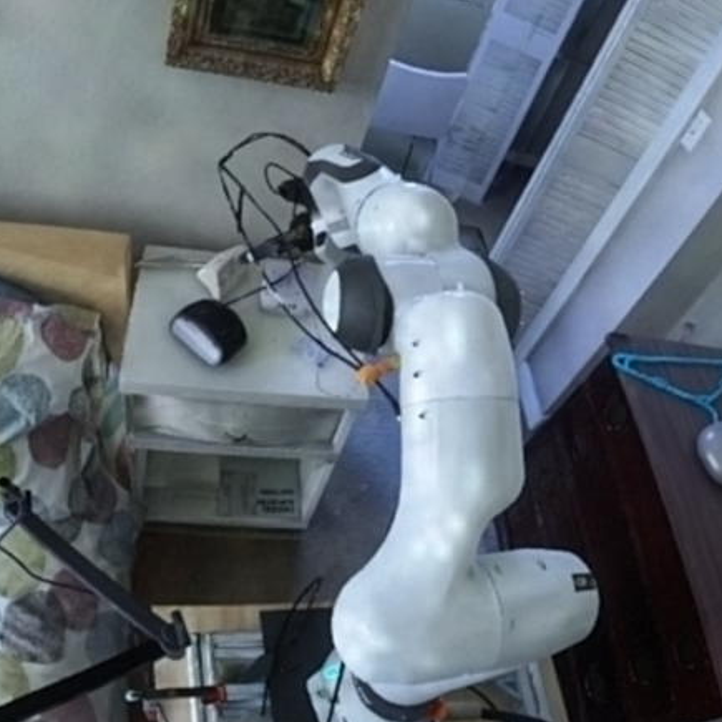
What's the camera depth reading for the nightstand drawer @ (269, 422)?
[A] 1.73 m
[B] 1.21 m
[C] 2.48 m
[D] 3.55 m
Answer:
B
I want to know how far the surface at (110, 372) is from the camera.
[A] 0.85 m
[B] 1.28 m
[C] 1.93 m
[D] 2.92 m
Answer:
B
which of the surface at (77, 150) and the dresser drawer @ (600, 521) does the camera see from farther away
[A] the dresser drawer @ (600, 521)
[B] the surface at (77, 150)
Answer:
A
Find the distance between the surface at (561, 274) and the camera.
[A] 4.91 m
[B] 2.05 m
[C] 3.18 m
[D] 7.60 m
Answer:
B
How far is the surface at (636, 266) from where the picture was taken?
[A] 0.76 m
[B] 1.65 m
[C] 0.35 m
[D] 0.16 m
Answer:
B
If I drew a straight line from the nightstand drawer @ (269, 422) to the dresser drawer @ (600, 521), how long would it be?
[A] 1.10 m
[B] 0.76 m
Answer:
B
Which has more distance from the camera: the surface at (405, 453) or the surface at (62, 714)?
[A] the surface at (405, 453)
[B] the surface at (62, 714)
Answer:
B
